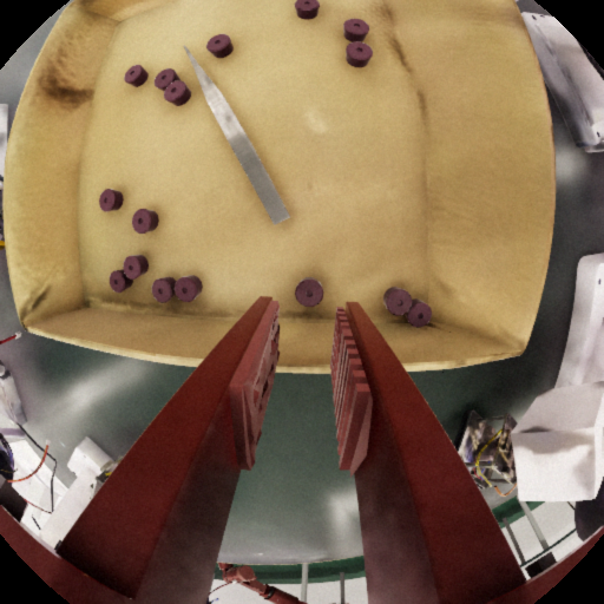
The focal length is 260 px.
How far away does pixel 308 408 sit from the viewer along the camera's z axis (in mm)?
153

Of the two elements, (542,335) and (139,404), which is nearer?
(542,335)

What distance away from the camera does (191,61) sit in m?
0.089

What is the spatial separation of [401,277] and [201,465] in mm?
121

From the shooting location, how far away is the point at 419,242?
118mm

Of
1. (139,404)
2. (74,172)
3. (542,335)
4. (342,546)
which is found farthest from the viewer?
(342,546)

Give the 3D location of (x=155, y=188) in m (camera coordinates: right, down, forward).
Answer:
(-0.078, -0.061, 0.115)

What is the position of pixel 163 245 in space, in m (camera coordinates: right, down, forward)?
(-0.074, -0.030, 0.125)

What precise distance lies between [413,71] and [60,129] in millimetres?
206

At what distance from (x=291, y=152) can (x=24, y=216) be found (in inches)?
6.15

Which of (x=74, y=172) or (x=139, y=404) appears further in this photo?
(x=139, y=404)

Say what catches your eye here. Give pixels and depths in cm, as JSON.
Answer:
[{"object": "small dark purple cylinder", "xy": [306, 295], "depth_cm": 11.8}, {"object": "steel tweezers", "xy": [238, 144], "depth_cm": 10.5}]

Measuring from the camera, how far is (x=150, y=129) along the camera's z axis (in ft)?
0.344

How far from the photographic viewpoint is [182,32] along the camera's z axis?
8.4cm

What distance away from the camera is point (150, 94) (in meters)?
0.098

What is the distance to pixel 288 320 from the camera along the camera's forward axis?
0.435 feet

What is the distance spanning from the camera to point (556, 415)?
79 millimetres

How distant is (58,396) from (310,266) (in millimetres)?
289
